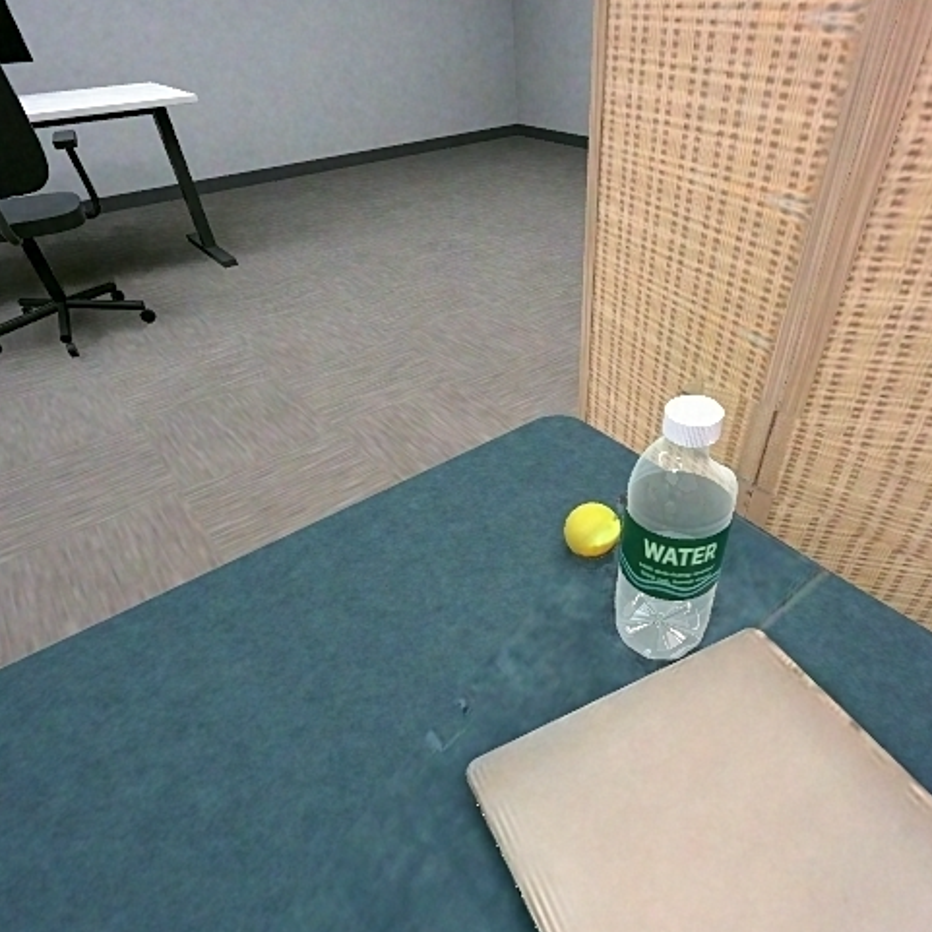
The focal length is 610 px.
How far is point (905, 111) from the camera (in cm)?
58.9
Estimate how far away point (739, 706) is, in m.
0.371
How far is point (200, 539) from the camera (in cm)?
164.1
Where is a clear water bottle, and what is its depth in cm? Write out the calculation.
Location: (683, 568)
Edge pixels: (622, 540), (722, 561)
Size in pixels = √((722 - 622)² + (561 - 540)²) = 102 px
Actual size ≈ 6.1 cm
Distance = focal length · actual size / size in pixels = 610 · 6.1 / 102 = 36.5 cm
